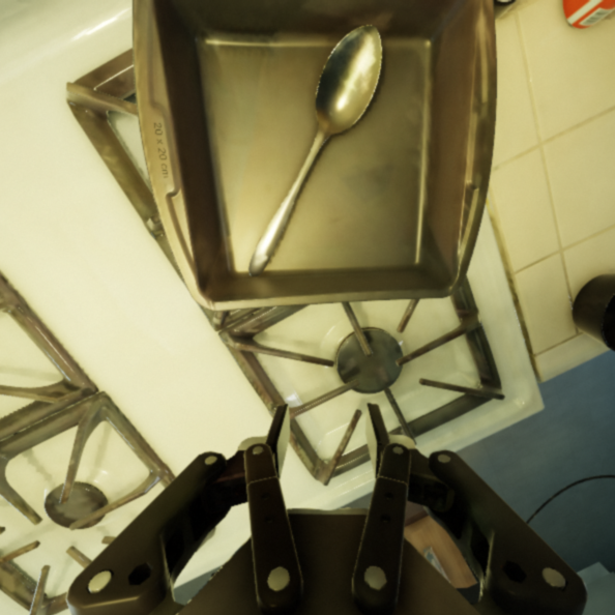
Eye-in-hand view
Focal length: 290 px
### Need the left-right offset of the silver spoon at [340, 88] wrt the fingertips. Report lengths in millimeters. Number only. Count right as positive.
9

### Which is nearer to the fingertips of the gripper, the surface at [315, 140] or the burner grate seen at [17, 444]?
surface at [315, 140]

### From the wrist cam's point of view, where is the surface at [499, 95] relative to the gripper's aim, horizontally and vertically (millimeters)? Number only. Positive means right and up.
158, 230

### How close are the fingertips to the surface at [303, 274], distance-wise (millimeters)? Number only.
138

### What forward distance along the approach axis separates the fingertips from the silver spoon (millimeters)? Number only.
113

### Forward distance along the gripper's pointing direction, fingertips to the surface at [499, 95] (millimeters)? Number only.
166

### Camera frame question: should the TCP go up or down to point at the silver spoon?
up

